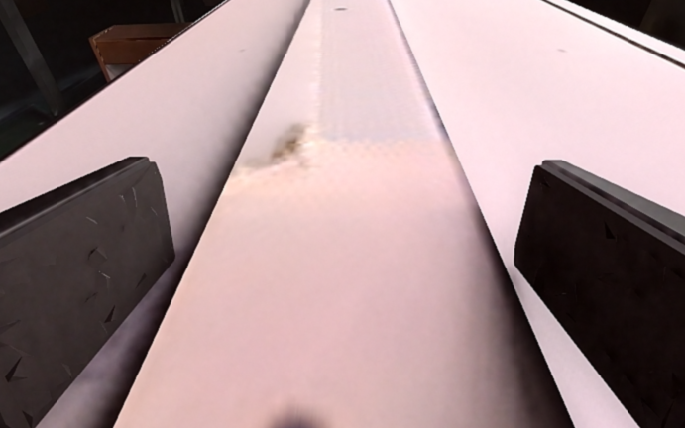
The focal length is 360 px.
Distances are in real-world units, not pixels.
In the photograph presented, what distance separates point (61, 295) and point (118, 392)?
2.7 centimetres

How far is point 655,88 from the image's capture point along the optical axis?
17.5 cm

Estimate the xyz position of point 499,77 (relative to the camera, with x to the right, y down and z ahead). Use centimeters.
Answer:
(8.2, -7.2, 18.8)

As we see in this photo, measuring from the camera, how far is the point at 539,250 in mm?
72

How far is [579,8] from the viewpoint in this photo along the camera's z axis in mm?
314

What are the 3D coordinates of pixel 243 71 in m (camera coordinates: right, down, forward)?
(-0.055, -0.079, 0.198)

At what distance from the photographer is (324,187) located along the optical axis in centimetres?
8.5

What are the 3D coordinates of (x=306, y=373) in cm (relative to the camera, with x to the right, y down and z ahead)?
(-0.5, 2.2, 5.2)

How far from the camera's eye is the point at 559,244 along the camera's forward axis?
0.065 metres

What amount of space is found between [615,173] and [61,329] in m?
0.150

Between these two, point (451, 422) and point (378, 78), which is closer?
point (451, 422)

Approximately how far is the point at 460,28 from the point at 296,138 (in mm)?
224

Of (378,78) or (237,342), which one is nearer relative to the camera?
(237,342)

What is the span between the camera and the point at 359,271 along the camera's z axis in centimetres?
6.6

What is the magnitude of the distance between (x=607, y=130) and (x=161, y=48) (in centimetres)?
25.3

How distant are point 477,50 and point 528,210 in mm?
186

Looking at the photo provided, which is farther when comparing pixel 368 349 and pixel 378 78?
pixel 378 78

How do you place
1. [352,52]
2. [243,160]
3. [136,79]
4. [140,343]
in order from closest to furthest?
1. [140,343]
2. [243,160]
3. [352,52]
4. [136,79]

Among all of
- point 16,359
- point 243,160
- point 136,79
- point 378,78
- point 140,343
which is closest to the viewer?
point 16,359

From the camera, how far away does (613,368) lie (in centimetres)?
5.3

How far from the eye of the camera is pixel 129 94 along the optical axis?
0.174 metres

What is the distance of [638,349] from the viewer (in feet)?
0.156

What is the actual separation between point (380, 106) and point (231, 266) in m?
0.077
